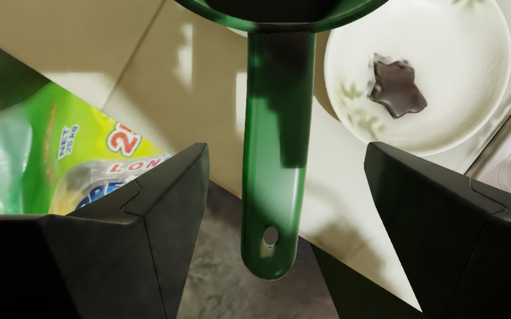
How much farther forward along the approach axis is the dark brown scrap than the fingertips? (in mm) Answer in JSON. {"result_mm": 118}
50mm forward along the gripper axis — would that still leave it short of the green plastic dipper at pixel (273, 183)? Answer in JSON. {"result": false}
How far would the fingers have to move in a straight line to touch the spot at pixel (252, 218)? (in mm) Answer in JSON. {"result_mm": 47}
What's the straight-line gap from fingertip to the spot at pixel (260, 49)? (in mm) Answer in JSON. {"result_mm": 49}
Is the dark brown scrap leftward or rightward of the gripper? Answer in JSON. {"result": "right"}
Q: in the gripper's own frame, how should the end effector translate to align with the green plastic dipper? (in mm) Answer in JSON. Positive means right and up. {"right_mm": -3, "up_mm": -25}
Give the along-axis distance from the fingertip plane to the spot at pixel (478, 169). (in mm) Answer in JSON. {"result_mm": 110}
